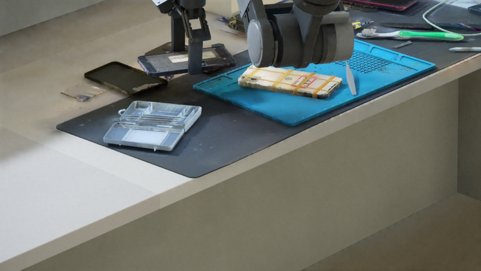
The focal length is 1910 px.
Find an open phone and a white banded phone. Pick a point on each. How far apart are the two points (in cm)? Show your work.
Open phone: pixel (151, 64), depth ≈ 304.4 cm
White banded phone: pixel (283, 85), depth ≈ 308.4 cm
Offset across the image ≈ 21.3 cm
Depth offset = 308.4 - 304.4 = 4.0 cm
Straight-line distance = √(offset across the image² + depth offset²) = √(21.3² + 4.0²) = 21.7 cm
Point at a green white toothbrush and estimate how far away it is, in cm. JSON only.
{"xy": [400, 34], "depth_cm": 328.4}
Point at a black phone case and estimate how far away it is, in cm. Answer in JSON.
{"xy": [109, 76], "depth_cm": 317.9}
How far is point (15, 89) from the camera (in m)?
3.151
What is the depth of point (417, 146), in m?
4.331
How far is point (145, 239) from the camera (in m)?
3.783
